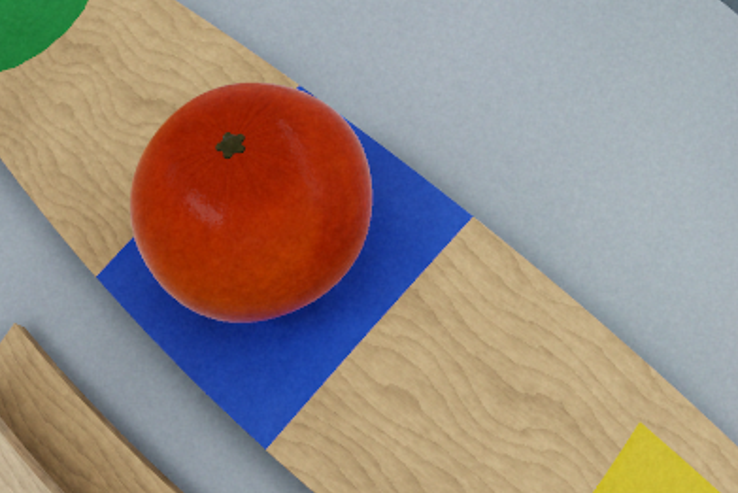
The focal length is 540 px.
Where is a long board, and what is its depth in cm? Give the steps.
Location: (65, 84)
Endpoints: (243, 429), (439, 189)
Size in the image = √((439 − 243)² + (429 − 189)²) = 310 px
Real size ≈ 11.0 cm
Distance from the camera = focal length × real size / size in the image = 540 × 11.0 / 310 = 19.2 cm
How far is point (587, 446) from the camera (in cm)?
17.9
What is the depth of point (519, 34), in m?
0.238
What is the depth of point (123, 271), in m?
0.172
